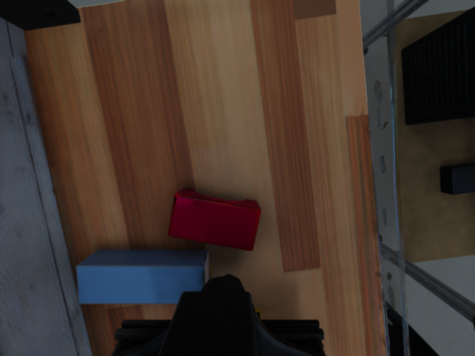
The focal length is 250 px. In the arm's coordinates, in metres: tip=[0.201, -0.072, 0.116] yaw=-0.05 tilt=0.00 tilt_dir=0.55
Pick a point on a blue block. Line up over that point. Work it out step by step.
Blue block: pixel (145, 269)
Spot straight below the gripper: (226, 265)
Error right in the image ≈ -0.056 m
Error up in the image ≈ 0.011 m
Image right, in the arm's axes = (cos(yaw), sin(yaw)) = (cos(-0.05), sin(-0.05)) = (0.999, -0.050)
Image up, in the arm's axes = (-sin(yaw), cos(yaw)) = (0.050, 0.999)
Move = error right × image right + error up × image up = -0.056 × (0.999, -0.050) + 0.011 × (0.050, 0.999) = (-0.055, 0.014) m
New position = tip + move = (0.201, -0.072) + (-0.055, 0.014) = (0.146, -0.058) m
Length of the move = √((-0.055)² + 0.014²) = 0.057 m
Lined up before the move (within 0.02 m)? 0.057 ≥ 0.02, so no
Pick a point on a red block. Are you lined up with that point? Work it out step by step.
Red block: pixel (186, 220)
Spot straight below the gripper: (226, 265)
Error right in the image ≈ -0.025 m
Error up in the image ≈ 0.046 m
Image right, in the arm's axes = (cos(yaw), sin(yaw)) = (cos(-0.05), sin(-0.05)) = (0.999, -0.050)
Image up, in the arm's axes = (-sin(yaw), cos(yaw)) = (0.050, 0.999)
Move = error right × image right + error up × image up = -0.025 × (0.999, -0.050) + 0.046 × (0.050, 0.999) = (-0.023, 0.047) m
New position = tip + move = (0.201, -0.072) + (-0.023, 0.047) = (0.178, -0.025) m
Length of the move = √((-0.023)² + 0.047²) = 0.052 m
Lined up (within 0.02 m)? 0.052 ≥ 0.02, so no
